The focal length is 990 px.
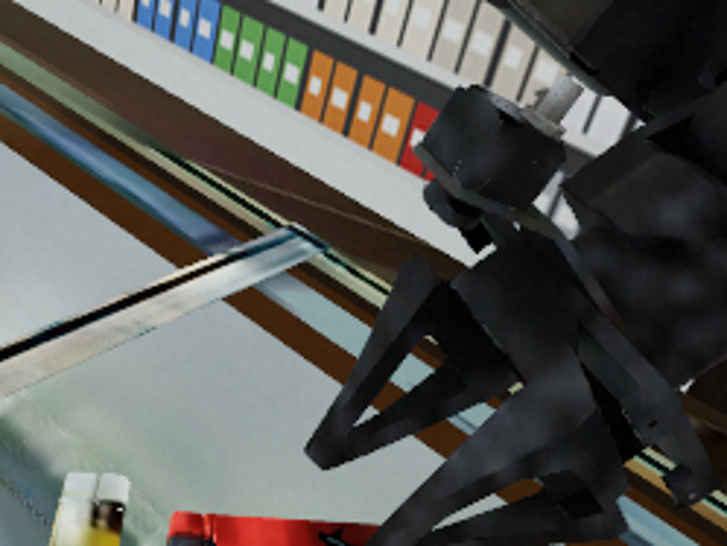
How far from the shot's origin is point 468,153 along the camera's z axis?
0.26m

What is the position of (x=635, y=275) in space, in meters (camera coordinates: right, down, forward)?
(0.078, 0.001, 0.306)

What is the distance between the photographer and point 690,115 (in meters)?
0.33

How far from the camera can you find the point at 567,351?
0.30 meters

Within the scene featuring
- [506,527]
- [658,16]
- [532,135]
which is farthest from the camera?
[658,16]

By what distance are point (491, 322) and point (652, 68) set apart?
206mm

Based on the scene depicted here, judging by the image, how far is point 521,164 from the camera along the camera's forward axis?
259 millimetres

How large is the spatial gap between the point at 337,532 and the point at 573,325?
117 millimetres

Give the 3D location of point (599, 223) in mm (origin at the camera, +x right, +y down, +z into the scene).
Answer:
(72, -15, 323)

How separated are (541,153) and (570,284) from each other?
0.197 feet

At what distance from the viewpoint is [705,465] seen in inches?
11.94

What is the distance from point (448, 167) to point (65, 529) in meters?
0.17

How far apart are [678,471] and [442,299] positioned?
0.283 ft

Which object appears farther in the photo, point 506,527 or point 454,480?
point 506,527

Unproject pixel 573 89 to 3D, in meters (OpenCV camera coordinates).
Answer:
(0.051, -0.046, 0.260)

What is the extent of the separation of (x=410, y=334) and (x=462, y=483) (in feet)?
0.19

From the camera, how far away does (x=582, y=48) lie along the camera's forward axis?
452mm

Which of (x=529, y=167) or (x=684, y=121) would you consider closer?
(x=529, y=167)

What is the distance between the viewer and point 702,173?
30.6 cm

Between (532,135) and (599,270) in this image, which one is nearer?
(532,135)

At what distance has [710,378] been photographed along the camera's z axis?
951mm

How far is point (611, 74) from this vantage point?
1.513 feet

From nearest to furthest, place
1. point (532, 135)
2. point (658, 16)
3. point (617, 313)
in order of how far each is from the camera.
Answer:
point (532, 135) < point (617, 313) < point (658, 16)
